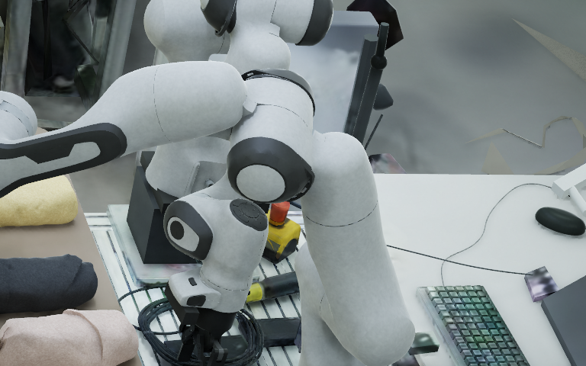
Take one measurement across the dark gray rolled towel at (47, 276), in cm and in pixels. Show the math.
Physical span ≈ 9.1 cm
Opposite edges: (46, 256), (49, 310)
Apparent span = √((49 - 46)² + (310 - 256)²) = 54 px
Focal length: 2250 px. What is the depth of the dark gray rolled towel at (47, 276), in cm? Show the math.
Depth = focal length × physical span / apparent span = 2250 × 9.1 / 54 = 379.2 cm
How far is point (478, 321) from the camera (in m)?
4.058
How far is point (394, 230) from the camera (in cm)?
430.1
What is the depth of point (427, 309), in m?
4.084
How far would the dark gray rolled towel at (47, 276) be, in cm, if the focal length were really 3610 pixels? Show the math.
Depth = focal length × physical span / apparent span = 3610 × 9.1 / 54 = 608.4 cm
